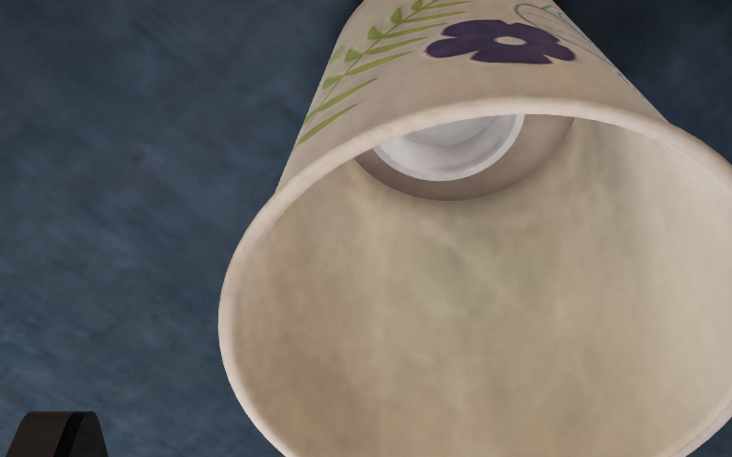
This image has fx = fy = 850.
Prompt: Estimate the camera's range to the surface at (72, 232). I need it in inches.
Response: 8.2 in

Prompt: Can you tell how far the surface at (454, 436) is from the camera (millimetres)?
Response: 145 mm

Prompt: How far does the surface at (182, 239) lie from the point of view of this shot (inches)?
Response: 8.2 in

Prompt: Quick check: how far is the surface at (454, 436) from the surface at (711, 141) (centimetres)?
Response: 9.5 cm

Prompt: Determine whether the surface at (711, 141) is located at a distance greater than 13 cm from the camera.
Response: yes

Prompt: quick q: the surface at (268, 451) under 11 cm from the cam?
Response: no

